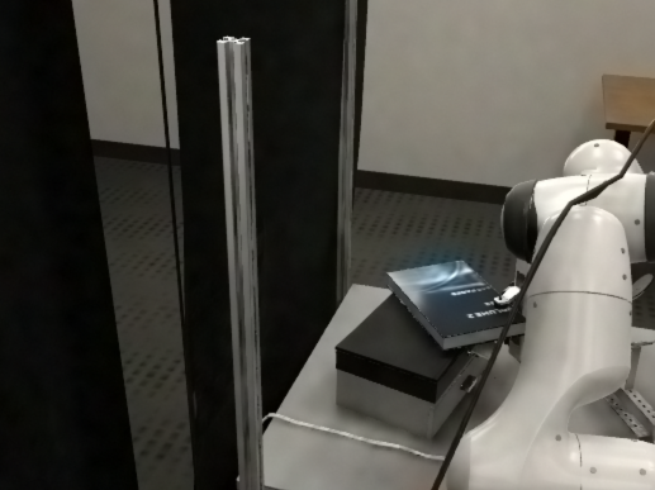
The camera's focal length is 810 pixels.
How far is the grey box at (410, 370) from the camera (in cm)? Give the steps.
Real size ≈ 22.2 cm
Opposite edges: (343, 338), (463, 396)
Size in pixels = √((463 − 343)² + (396 − 338)²) = 133 px
Depth = focal length × real size / size in pixels = 810 × 22.2 / 133 = 135.2 cm
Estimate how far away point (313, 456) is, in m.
1.225
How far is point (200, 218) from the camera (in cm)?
110.6
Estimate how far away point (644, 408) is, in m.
1.343
